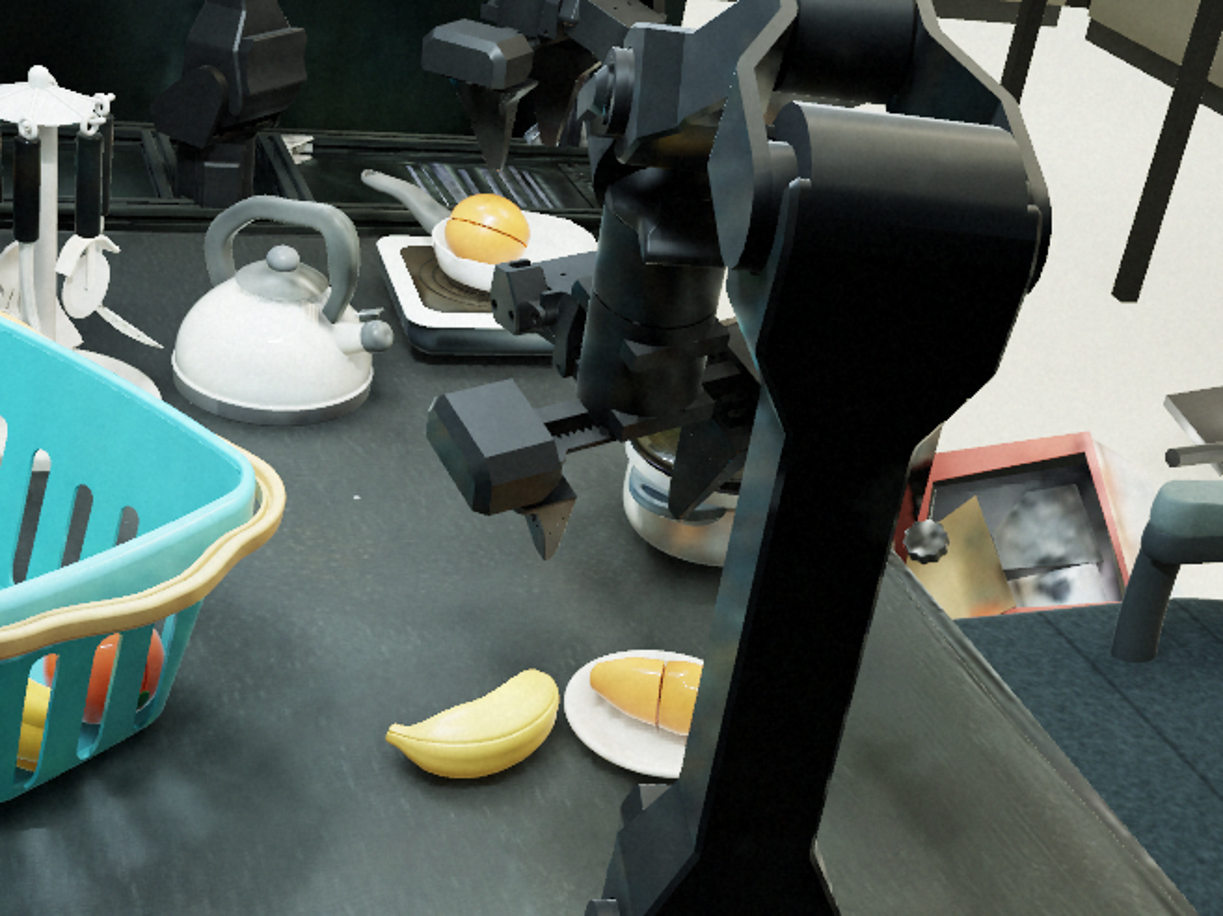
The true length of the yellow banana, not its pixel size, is 3.0 inches.
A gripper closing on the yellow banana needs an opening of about 1.4 inches.
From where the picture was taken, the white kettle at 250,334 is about 40.9 inches away.
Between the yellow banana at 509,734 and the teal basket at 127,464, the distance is 8.6 inches.
